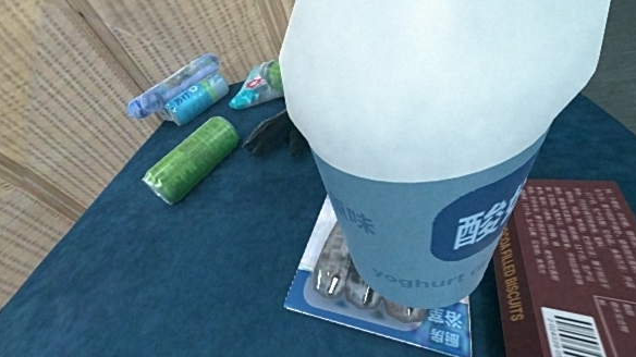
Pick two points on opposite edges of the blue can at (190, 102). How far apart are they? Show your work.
Real size ≈ 14.8 cm
Opposite edges: (170, 117), (224, 79)
Size in pixels = √((224 - 170)² + (117 - 79)²) = 66 px
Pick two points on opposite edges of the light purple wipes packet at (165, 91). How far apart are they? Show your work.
Real size ≈ 23.2 cm
Opposite edges: (128, 116), (218, 57)
Size in pixels = √((218 - 128)² + (116 - 57)²) = 108 px
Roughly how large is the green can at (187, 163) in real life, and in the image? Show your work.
Real size ≈ 14.3 cm
Opposite edges: (155, 192), (231, 125)
Size in pixels = √((231 - 155)² + (192 - 125)²) = 101 px
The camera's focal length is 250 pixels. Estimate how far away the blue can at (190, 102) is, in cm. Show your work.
Distance from the camera = focal length × real size / size in pixels = 250 × 14.8 / 66 = 56.1 cm
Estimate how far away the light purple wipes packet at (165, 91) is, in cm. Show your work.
Distance from the camera = focal length × real size / size in pixels = 250 × 23.2 / 108 = 53.7 cm
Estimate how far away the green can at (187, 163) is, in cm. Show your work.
Distance from the camera = focal length × real size / size in pixels = 250 × 14.3 / 101 = 35.4 cm
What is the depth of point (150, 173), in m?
0.339
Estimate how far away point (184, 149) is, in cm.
35.8
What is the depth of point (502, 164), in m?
0.052
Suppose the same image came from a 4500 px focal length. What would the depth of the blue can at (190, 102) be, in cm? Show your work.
Distance from the camera = focal length × real size / size in pixels = 4500 × 14.8 / 66 = 1009.1 cm
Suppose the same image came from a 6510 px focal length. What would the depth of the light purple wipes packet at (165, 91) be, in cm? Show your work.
Distance from the camera = focal length × real size / size in pixels = 6510 × 23.2 / 108 = 1398.4 cm
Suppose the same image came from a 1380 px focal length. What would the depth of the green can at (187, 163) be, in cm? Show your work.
Distance from the camera = focal length × real size / size in pixels = 1380 × 14.3 / 101 = 195.4 cm
